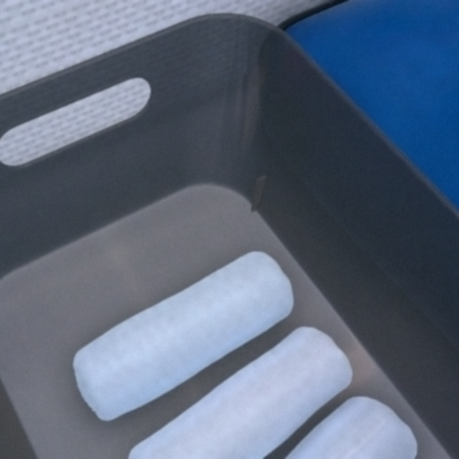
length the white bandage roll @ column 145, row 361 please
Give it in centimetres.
7.9 cm.
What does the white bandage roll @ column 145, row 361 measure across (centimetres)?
2.6 cm.
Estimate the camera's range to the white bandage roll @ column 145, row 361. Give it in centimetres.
20.7 cm.
